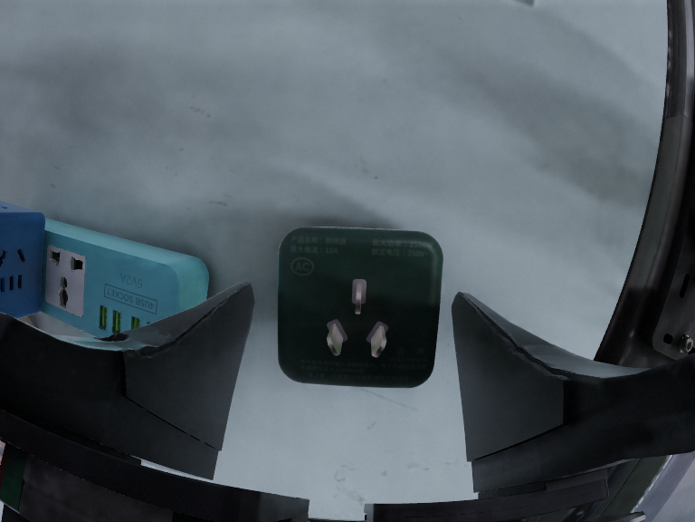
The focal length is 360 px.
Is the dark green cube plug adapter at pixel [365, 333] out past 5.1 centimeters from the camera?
Yep
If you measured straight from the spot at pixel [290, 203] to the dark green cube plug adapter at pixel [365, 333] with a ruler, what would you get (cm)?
8.4 centimeters
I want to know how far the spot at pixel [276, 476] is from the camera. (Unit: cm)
19.3 centimeters
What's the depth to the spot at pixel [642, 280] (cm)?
17.3 centimeters
